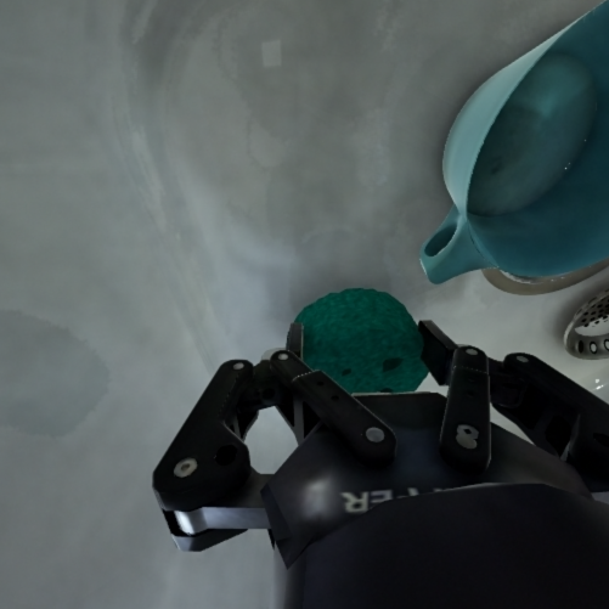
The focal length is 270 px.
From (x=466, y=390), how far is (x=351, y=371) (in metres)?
0.080

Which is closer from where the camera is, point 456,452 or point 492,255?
point 456,452

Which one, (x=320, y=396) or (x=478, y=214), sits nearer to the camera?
(x=320, y=396)

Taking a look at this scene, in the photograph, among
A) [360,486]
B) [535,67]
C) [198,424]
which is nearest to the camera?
[360,486]

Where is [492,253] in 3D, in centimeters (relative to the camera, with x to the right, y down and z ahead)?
(9.8, -2.4, 13.6)

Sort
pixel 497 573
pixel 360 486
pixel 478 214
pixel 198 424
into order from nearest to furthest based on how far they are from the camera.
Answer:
pixel 497 573 → pixel 360 486 → pixel 198 424 → pixel 478 214

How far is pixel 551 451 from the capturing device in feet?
0.293

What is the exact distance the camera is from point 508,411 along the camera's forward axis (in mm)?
109

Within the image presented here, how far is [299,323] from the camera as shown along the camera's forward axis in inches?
6.17

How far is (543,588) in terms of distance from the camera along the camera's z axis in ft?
0.078

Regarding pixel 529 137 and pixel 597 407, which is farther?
pixel 529 137

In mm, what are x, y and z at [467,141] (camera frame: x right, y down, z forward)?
(70, -67, 117)

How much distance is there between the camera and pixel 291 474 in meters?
0.067

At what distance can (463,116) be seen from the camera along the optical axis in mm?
136

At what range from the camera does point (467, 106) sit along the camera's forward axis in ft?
0.453

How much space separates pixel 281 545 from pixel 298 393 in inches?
1.82

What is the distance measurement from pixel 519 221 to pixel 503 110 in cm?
5.9

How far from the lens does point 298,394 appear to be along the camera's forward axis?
9.5 centimetres

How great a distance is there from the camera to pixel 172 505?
0.212 feet

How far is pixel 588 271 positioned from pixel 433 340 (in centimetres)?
16.6

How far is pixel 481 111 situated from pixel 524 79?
0.162ft

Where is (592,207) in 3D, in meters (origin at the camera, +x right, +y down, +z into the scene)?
(0.149, -0.048, 0.135)

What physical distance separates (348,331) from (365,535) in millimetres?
108
